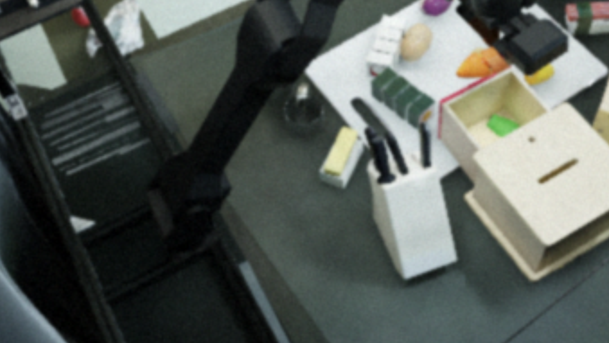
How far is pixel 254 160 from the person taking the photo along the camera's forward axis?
3.921 ft

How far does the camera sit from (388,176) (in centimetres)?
100.4

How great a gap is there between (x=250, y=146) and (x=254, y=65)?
1.145 feet

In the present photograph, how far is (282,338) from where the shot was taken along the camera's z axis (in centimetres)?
105.8

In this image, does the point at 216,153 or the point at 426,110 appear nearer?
the point at 216,153

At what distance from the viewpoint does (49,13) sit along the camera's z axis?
4.378 feet

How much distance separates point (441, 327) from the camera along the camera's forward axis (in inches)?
41.30

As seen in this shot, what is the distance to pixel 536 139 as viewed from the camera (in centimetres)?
104.7

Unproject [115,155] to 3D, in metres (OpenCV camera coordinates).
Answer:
(-0.276, -0.024, 1.220)

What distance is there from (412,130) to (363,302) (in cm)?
26.7

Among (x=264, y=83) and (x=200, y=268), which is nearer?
(x=264, y=83)

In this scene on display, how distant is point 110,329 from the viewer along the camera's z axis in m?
1.069

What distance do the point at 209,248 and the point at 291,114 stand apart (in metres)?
0.247

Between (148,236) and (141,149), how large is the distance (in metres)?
0.143

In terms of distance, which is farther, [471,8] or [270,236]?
[270,236]

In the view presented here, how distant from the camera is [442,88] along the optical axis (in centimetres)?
122.2

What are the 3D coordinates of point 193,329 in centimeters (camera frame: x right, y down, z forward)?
(-14.3, 20.3, 107.5)
